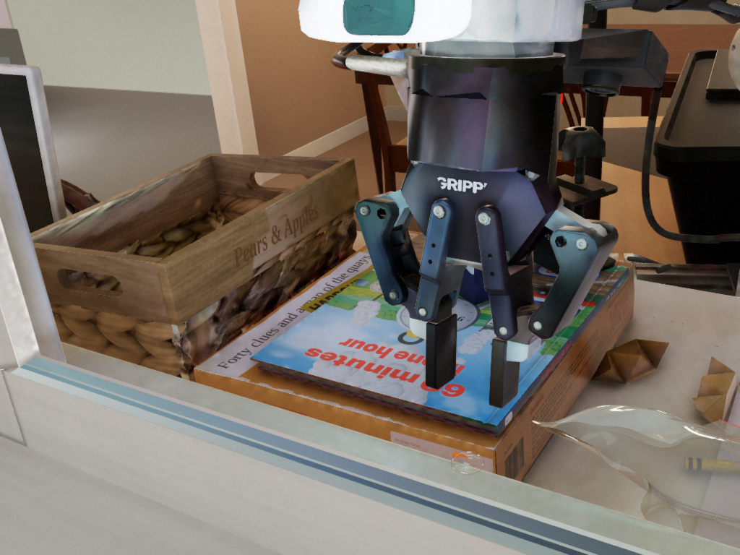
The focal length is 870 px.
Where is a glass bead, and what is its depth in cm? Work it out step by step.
Pixel: (476, 462)
Edges: (450, 462), (483, 462)
Span in pixels = 483 - 450 = 33 px
Actual span ≈ 1.8 cm
Distance from the camera = focal length × actual span / span in pixels = 870 × 1.8 / 33 = 47.5 cm
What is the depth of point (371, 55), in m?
0.54
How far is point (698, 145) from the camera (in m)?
1.20
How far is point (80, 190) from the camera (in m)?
1.79
